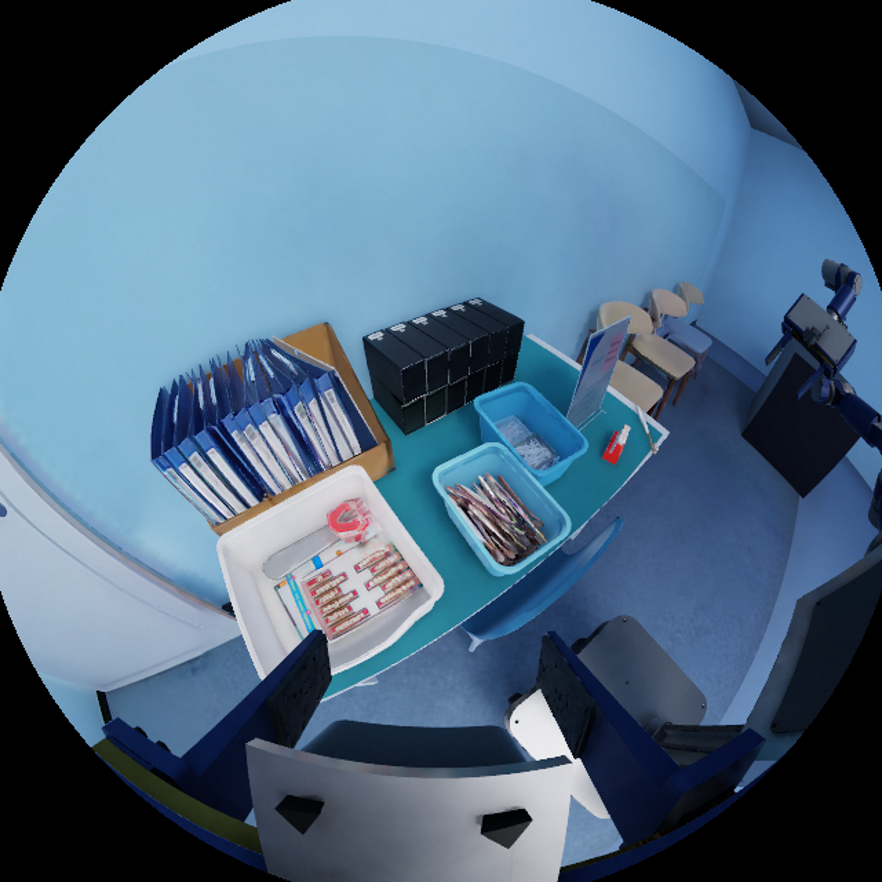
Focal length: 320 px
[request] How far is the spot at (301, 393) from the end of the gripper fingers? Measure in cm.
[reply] It's 43.5cm.
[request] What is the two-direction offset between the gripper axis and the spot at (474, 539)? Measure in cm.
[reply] You'd move 5.5cm to the right and 2.0cm down.
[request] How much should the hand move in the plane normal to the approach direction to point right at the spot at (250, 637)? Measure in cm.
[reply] Go 29.3cm to the left and 18.4cm down.
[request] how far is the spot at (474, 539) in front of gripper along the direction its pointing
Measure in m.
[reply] Looks like 0.372m.
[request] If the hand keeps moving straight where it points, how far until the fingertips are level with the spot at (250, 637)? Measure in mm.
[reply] 284mm from the fingertips.
